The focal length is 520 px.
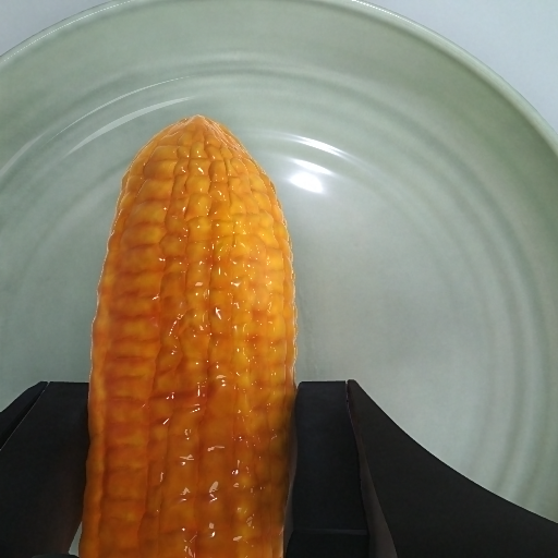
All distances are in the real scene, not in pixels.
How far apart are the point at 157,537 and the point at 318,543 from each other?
0.031 metres

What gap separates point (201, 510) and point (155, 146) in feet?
0.232

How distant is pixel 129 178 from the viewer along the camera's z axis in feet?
0.351

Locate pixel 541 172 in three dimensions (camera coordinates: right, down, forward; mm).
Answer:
(67, -27, 133)

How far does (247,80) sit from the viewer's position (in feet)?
0.501

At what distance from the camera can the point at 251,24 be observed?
0.143m

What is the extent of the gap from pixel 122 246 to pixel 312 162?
71 mm

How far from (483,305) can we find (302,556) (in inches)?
3.82

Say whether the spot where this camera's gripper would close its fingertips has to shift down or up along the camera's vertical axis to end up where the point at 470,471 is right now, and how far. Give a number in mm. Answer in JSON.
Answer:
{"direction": "down", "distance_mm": 20}

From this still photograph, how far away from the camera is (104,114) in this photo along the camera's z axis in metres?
0.152

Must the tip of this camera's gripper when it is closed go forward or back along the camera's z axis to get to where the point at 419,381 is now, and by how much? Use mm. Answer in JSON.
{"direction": "forward", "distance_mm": 30}

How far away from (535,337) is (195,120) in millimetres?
104

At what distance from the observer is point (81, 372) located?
0.144 m

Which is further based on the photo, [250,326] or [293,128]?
[293,128]

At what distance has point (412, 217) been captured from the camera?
14.9 cm

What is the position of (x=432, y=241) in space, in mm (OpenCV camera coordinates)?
(43, -11, 148)

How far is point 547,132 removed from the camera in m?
0.127

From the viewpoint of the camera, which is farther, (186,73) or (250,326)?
(186,73)

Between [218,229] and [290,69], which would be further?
[290,69]

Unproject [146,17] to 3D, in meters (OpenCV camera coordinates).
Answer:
(-0.035, -0.070, 0.139)

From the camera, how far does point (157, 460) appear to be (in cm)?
8.8

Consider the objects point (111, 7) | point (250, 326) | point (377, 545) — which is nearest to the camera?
point (377, 545)

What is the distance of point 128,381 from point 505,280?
0.343ft

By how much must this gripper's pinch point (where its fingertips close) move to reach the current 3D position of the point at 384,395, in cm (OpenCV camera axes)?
(4.5, 0.1, 2.9)

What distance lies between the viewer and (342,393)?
103mm

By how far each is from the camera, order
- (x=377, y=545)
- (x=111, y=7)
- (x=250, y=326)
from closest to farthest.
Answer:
(x=377, y=545) → (x=250, y=326) → (x=111, y=7)

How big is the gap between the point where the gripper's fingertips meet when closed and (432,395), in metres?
0.065
